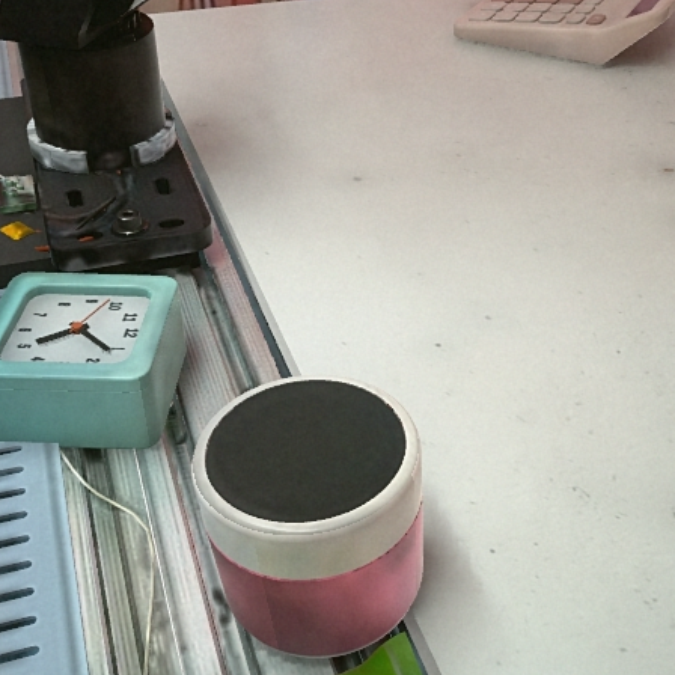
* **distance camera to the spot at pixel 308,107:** 0.578 metres
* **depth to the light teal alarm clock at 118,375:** 0.330 metres
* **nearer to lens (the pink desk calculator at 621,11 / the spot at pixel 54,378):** the spot at pixel 54,378
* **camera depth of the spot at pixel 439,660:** 0.273 metres
